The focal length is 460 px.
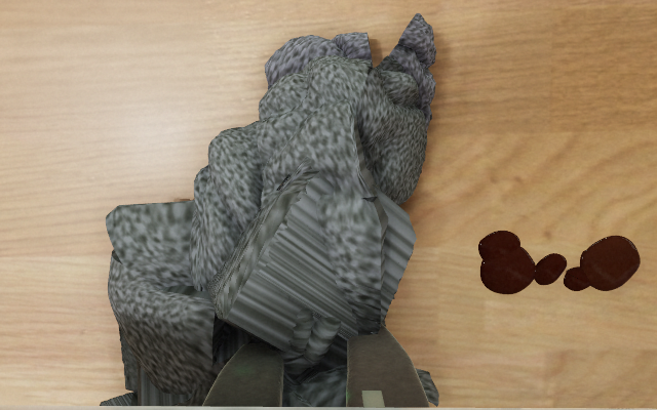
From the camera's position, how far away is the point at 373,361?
0.433ft

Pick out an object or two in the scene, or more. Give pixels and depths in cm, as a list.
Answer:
- spill drop [608,274]: 20.5 cm
- dark grey cloth [295,268]: 14.5 cm

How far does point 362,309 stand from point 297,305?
0.021 meters

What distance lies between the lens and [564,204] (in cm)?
20.3

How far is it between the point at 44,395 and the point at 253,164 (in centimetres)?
15.5

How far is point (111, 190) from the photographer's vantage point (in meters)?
0.203

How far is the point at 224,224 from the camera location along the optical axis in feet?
0.533

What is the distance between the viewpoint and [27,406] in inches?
4.22

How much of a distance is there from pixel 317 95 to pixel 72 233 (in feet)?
0.426

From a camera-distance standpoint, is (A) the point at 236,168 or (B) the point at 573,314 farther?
(B) the point at 573,314

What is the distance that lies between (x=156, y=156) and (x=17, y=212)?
0.221ft

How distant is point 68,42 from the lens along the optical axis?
0.195 metres

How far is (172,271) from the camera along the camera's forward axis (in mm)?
168

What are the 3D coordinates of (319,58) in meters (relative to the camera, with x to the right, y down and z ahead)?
(-0.003, -0.054, 0.169)

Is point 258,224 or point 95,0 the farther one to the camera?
point 95,0

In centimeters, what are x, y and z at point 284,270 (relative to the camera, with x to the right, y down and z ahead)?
(-1.4, 2.0, 14.4)

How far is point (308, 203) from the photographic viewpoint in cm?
14.8

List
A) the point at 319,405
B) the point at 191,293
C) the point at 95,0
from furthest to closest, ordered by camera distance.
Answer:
the point at 95,0, the point at 191,293, the point at 319,405
